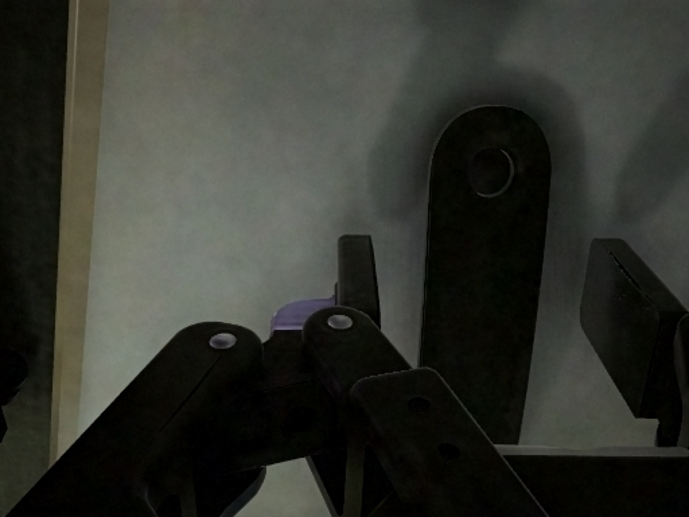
Q: Compare the depth of the black spoon at (495, 243) and point (534, 450); which is closer to the camera?
A: point (534, 450)
Q: Point (436, 181) closer than point (261, 427)? (yes/no)
A: no
Q: Depth reading at point (635, 512)?
A: 8.7 cm
Q: If you measured straight from point (610, 7) to the black spoon at (495, 243) with a ruler, what would you get?
A: 5.1 cm
Q: Depth comparison between point (665, 508) and point (610, 7): which is farther?
A: point (610, 7)
